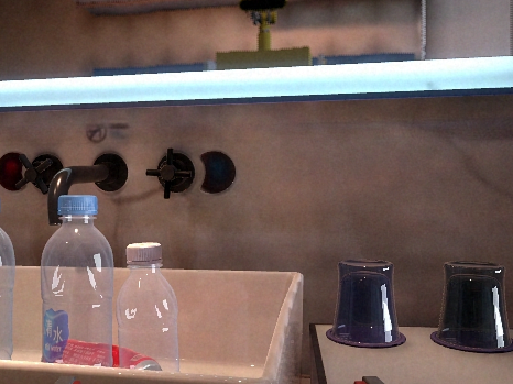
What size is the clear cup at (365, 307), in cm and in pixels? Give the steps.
True size ≈ 9.9 cm
Edge pixels: (365, 259), (365, 344)
Size in the image = 344 - 259 = 85 px
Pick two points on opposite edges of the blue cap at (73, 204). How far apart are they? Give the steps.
True size ≈ 3.1 cm
Edge pixels: (58, 204), (96, 204)
Size in the image = 96 - 58 = 38 px
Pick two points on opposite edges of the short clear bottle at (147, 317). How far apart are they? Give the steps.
True size ≈ 5.2 cm
Edge pixels: (116, 319), (177, 317)
Size in the image = √((177 - 116)² + (319 - 317)²) = 61 px
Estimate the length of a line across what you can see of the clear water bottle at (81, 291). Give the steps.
True size ≈ 5.9 cm
Edge pixels: (41, 291), (113, 291)
Size in the image = 113 - 41 = 72 px
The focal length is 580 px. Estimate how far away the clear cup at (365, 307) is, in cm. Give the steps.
Distance from the camera = focal length × true size / size in the image = 580 × 9.9 / 85 = 67.6 cm
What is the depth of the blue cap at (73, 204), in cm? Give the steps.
Distance from the camera = focal length × true size / size in the image = 580 × 3.1 / 38 = 47.3 cm
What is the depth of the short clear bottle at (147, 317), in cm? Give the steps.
Distance from the camera = focal length × true size / size in the image = 580 × 5.2 / 61 = 49.4 cm
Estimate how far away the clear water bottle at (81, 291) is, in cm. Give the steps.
Distance from the camera = focal length × true size / size in the image = 580 × 5.9 / 72 = 47.5 cm
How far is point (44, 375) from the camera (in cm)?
39.0
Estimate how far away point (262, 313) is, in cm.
71.7
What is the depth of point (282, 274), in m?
0.72
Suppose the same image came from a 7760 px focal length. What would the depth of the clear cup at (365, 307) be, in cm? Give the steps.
Distance from the camera = focal length × true size / size in the image = 7760 × 9.9 / 85 = 903.8 cm
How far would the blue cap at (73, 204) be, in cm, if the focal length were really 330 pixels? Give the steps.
Distance from the camera = focal length × true size / size in the image = 330 × 3.1 / 38 = 26.9 cm
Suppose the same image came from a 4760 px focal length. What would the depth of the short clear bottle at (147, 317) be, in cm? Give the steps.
Distance from the camera = focal length × true size / size in the image = 4760 × 5.2 / 61 = 405.8 cm
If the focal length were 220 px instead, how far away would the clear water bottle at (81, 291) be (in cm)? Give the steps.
Distance from the camera = focal length × true size / size in the image = 220 × 5.9 / 72 = 18.0 cm
